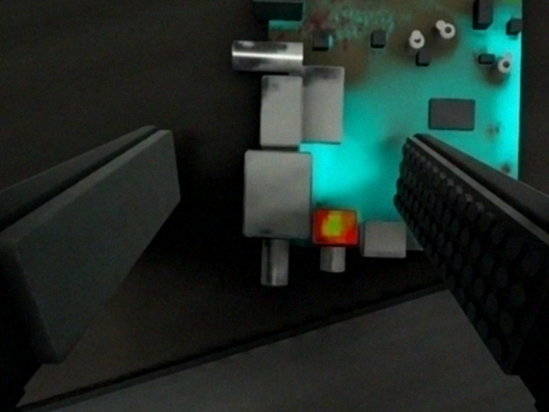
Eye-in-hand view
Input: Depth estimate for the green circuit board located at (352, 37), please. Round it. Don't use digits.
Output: five inches
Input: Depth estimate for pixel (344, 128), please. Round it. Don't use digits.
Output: five inches
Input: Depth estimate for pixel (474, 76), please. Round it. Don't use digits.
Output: five inches
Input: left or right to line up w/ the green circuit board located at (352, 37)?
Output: right
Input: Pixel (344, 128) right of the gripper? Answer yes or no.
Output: yes
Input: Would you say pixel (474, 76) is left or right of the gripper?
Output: right
